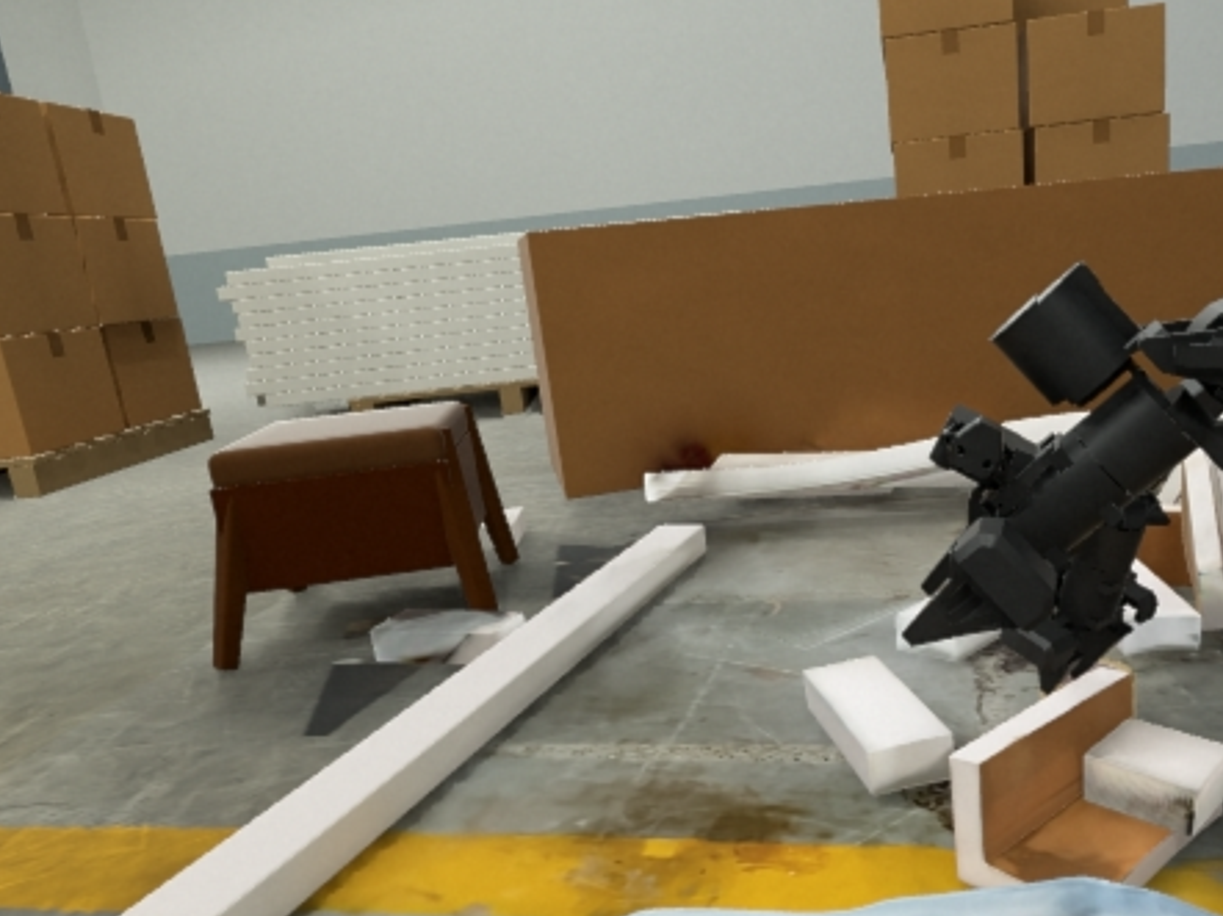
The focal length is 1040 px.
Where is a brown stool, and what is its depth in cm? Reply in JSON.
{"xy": [283, 532], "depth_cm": 150.0}
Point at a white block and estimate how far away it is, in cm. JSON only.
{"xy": [848, 712], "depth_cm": 106.7}
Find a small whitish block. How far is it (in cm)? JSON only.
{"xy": [1163, 795], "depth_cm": 84.1}
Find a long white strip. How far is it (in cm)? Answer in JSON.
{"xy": [413, 759], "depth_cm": 106.8}
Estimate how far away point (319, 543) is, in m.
1.511
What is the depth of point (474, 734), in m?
1.171
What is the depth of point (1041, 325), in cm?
59.0
